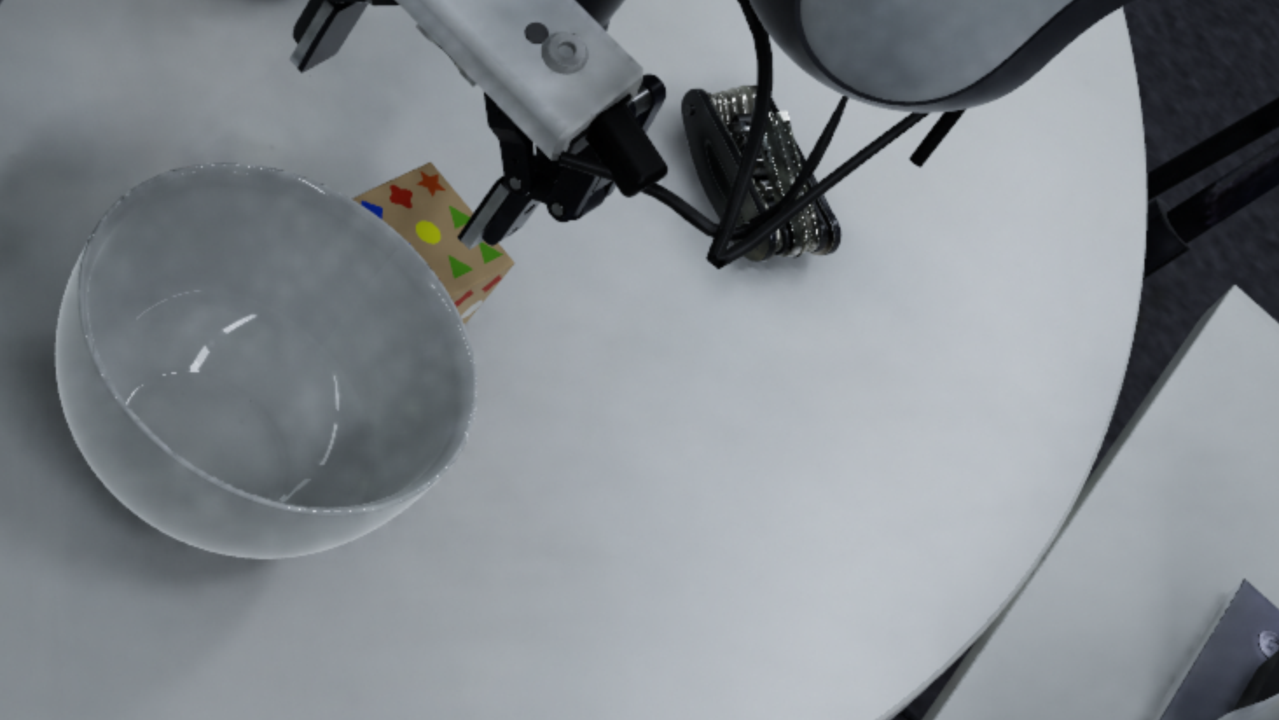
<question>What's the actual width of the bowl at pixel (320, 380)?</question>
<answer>That'd be about 0.15 m.</answer>
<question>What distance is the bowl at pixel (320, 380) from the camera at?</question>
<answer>About 1.27 m.</answer>
